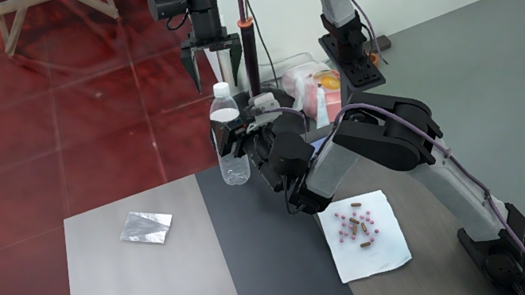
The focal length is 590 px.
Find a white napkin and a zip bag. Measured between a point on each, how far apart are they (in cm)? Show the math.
White napkin: pixel (396, 248), depth ≈ 111.5 cm
Zip bag: pixel (151, 228), depth ≈ 123.9 cm
Gap in the image plane ≈ 47.8 cm
Depth gap = 123.9 - 111.5 = 12.4 cm
Straight-line distance = √(gap in the image plane² + depth gap²) = √(47.8² + 12.4²) = 49.4 cm
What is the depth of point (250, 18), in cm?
196.5
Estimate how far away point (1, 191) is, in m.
2.433
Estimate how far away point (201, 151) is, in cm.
237.0
